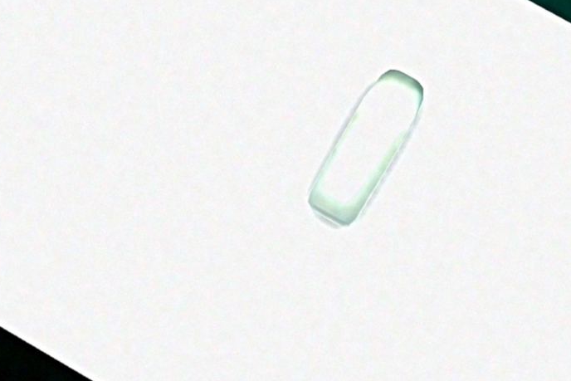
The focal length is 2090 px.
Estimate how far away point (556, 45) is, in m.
1.317
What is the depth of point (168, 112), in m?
1.323
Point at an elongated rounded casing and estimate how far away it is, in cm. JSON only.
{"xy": [373, 157], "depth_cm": 128.4}
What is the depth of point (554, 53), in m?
1.316
